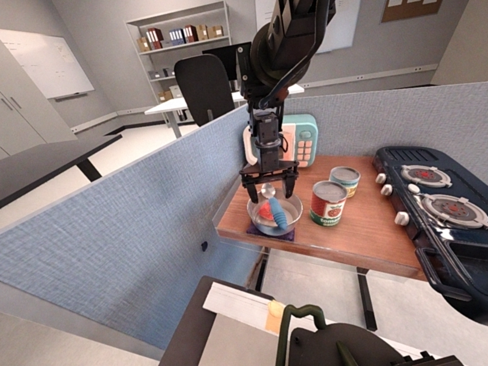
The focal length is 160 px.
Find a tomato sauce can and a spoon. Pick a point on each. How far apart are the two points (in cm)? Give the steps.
Tomato sauce can: pixel (327, 210), depth ≈ 33.3 cm
Spoon: pixel (266, 188), depth ≈ 39.6 cm
Offset across the image ≈ 12.4 cm
Depth offset = 39.6 - 33.3 = 6.3 cm
Straight-line distance = √(offset across the image² + depth offset²) = √(12.4² + 6.3²) = 13.9 cm
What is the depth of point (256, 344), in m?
0.226
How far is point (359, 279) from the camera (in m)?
0.871
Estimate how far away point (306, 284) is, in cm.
90.7
